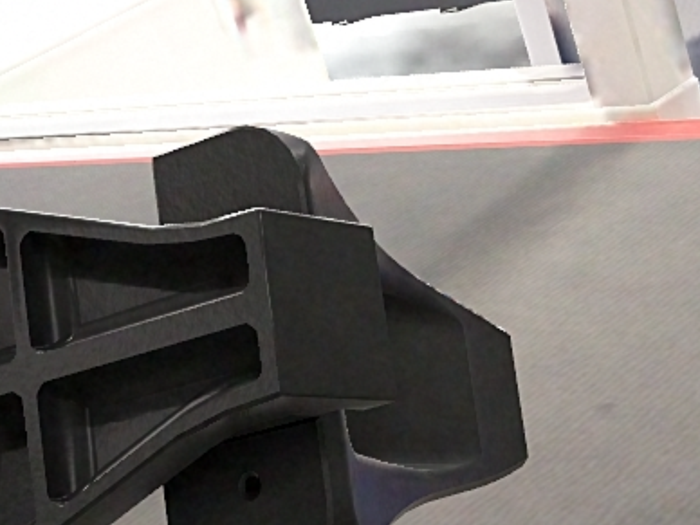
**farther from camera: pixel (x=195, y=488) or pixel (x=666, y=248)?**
Pixel (x=666, y=248) is deeper.

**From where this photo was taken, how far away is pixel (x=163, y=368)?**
Looks like 24.4 centimeters.

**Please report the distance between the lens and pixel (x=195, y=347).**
About 23.9 centimeters from the camera.

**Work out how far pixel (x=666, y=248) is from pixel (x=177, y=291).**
Around 60.8 centimeters.

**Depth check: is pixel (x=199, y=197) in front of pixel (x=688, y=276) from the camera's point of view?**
yep

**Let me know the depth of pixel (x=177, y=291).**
Its depth is about 24.5 centimeters.

